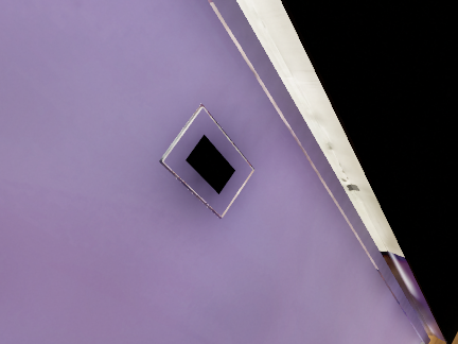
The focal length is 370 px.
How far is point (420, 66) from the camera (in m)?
0.571
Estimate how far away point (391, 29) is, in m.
0.496
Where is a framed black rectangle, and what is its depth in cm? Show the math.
Pixel: (209, 155)
Edge pixels: (200, 175), (221, 154)
Span in pixels = √((221 - 200)² + (175 - 154)²) = 30 px
Actual span ≈ 3.7 cm
Distance from the camera = focal length · actual span / span in pixels = 370 · 3.7 / 30 = 45.6 cm
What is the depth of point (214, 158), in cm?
44.0
